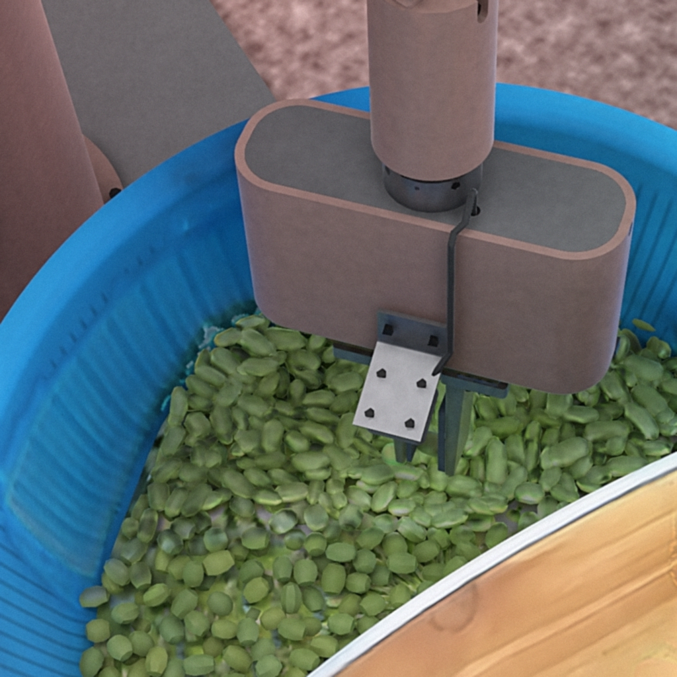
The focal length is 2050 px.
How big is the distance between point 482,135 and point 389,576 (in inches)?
11.80

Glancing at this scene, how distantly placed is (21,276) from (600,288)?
0.728m

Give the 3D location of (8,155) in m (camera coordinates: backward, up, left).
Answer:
(-1.258, 0.112, 0.202)

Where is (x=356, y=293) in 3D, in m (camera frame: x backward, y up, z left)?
(-0.774, 0.017, -0.007)

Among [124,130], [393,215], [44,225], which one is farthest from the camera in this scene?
[124,130]

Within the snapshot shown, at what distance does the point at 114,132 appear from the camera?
1.550 metres

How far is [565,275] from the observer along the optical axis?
72.5 cm

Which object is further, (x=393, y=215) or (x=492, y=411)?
(x=492, y=411)

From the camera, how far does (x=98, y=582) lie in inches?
37.63

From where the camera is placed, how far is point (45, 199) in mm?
1340

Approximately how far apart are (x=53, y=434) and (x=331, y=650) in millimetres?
159

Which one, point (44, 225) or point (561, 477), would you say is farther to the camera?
point (44, 225)

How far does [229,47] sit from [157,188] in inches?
26.96

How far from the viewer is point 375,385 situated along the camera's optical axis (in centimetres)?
78.1

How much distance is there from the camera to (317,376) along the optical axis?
0.985m

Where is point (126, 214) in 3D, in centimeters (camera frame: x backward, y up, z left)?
(-90.4, 5.5, 9.3)

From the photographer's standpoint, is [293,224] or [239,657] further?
[239,657]

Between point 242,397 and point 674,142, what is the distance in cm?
23.6

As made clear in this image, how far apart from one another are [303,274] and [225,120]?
79.1 cm

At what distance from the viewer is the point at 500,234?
0.726m

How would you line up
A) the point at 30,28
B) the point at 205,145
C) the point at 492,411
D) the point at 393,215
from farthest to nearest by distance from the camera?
the point at 30,28 → the point at 492,411 → the point at 205,145 → the point at 393,215

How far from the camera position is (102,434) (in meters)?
0.956

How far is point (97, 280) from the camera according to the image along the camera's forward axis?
90.3 centimetres
